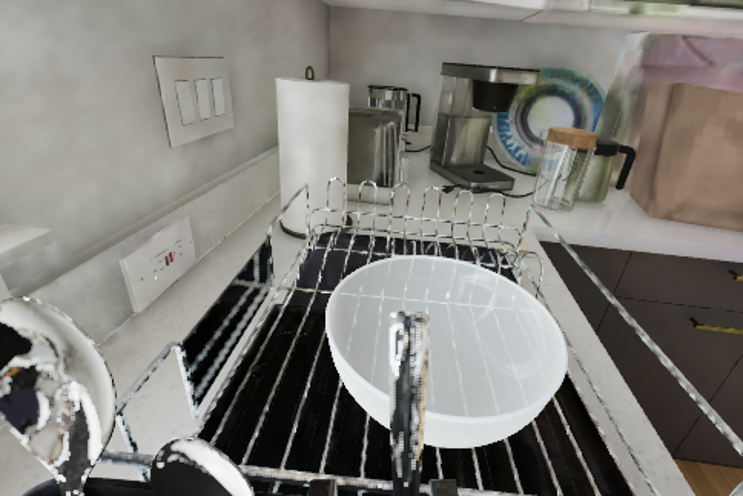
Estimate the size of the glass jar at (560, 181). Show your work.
Actual size ≈ 21.5 cm
Endpoints: (554, 211), (573, 127)
Size in the image = √((573 - 554)² + (211 - 127)²) = 86 px
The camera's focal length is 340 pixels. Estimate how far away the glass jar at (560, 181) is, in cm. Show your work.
Distance from the camera = focal length · actual size / size in the image = 340 · 21.5 / 86 = 85.0 cm
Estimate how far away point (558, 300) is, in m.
0.55
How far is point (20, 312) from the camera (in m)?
0.11
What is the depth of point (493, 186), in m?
1.00
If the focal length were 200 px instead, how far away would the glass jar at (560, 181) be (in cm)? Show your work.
Distance from the camera = focal length · actual size / size in the image = 200 · 21.5 / 86 = 50.0 cm
